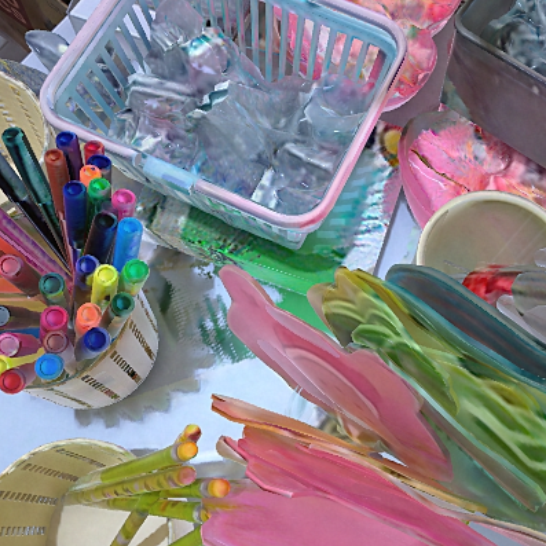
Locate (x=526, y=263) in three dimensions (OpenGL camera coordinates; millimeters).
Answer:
(134, 5, -376)

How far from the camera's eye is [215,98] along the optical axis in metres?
0.39

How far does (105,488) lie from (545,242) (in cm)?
23.8

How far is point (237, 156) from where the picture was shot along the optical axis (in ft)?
1.33

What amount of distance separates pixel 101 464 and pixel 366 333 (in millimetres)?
210

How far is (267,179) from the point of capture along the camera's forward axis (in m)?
0.41

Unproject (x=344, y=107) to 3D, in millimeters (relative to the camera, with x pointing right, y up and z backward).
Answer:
(42, 96, -420)

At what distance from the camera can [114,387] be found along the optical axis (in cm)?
38.9

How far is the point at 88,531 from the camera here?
1.308 feet

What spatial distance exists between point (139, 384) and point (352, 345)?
0.21m

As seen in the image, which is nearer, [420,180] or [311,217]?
[311,217]

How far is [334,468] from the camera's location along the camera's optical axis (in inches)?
11.53

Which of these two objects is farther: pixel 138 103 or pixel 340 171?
pixel 138 103

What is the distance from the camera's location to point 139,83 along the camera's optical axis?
39.8 cm

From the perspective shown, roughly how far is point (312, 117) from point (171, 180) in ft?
0.32

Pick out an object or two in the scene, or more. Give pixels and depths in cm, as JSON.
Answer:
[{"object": "light blue pink basket", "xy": [394, 57], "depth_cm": 37.8}]

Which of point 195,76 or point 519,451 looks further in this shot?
point 195,76

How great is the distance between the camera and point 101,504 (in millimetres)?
361
